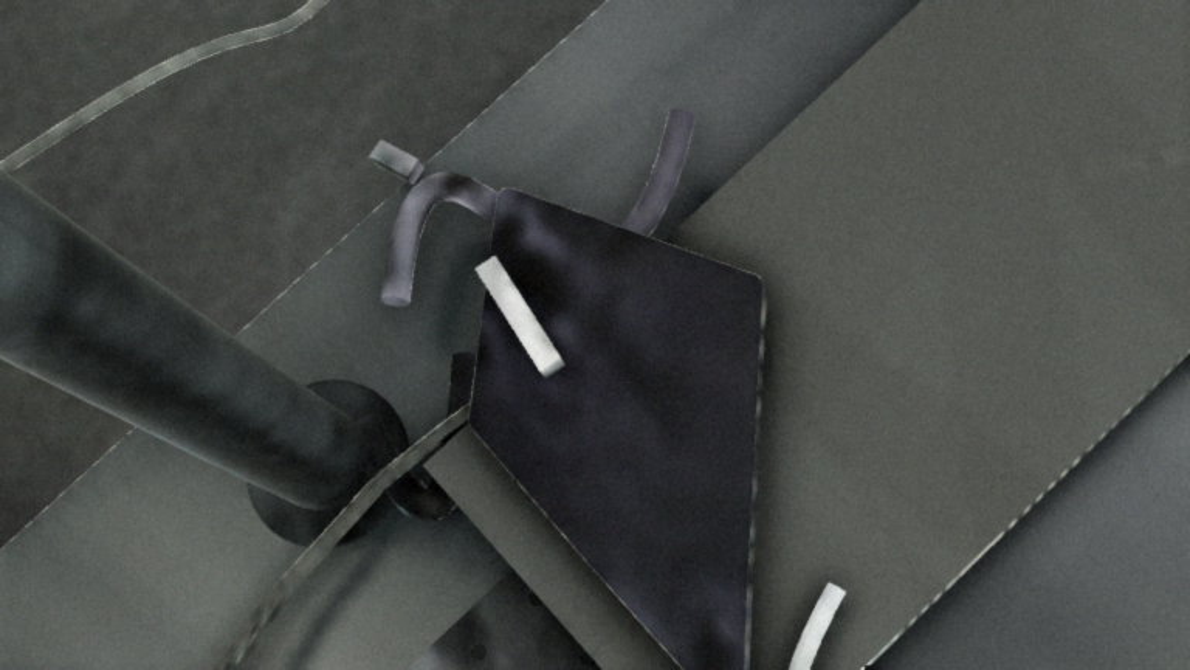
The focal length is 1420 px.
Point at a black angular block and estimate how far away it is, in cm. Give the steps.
Location: (597, 453)
Opposite edges: (468, 422), (759, 436)
Span in the image = √((759 - 468)² + (436 - 422)²) = 291 px
Actual span ≈ 9.3 cm
Depth = focal length × actual span / span in the image = 1420 × 9.3 / 291 = 45.4 cm
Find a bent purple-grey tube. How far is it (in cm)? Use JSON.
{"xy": [420, 205], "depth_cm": 48.6}
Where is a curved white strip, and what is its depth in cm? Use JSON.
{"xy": [808, 652], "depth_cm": 42.3}
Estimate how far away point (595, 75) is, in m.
0.527
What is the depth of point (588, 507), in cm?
43.8
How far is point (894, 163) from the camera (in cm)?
47.2
